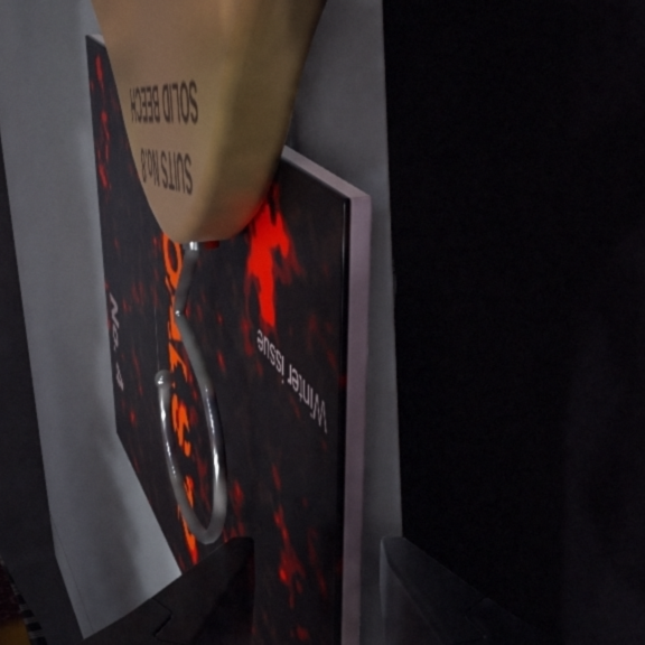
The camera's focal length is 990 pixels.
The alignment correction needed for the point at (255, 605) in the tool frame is 1.3 cm to the left and 3.3 cm down.
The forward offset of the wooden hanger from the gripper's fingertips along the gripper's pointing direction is 0.9 cm.
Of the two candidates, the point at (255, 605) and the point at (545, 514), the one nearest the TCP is the point at (255, 605).
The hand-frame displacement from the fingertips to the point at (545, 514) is 7.3 cm to the right, 7.0 cm down and 11.7 cm forward.
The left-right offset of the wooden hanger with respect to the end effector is 1.9 cm to the left.
